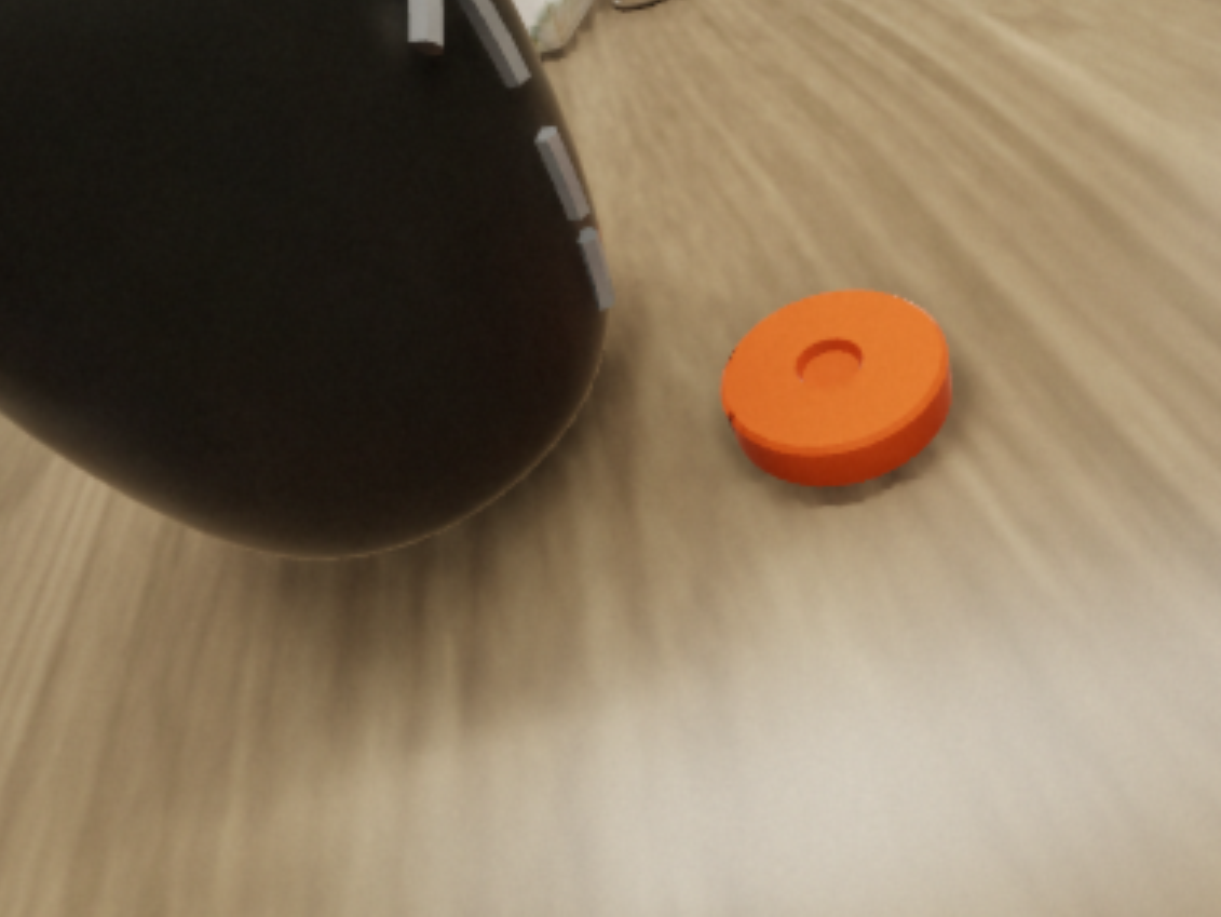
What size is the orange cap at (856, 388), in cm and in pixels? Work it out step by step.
Actual size ≈ 3.5 cm
Edge pixels: (722, 388), (952, 388)
Apparent size = 952 − 722 = 230 px
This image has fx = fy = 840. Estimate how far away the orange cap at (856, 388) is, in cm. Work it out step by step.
Distance from the camera = focal length × actual size / apparent size = 840 × 3.5 / 230 = 12.8 cm
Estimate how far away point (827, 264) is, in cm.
16.2
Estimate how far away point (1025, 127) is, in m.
0.170
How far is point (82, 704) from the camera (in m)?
0.146
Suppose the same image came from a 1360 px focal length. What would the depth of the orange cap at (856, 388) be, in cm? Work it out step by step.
Distance from the camera = focal length × actual size / apparent size = 1360 × 3.5 / 230 = 20.7 cm
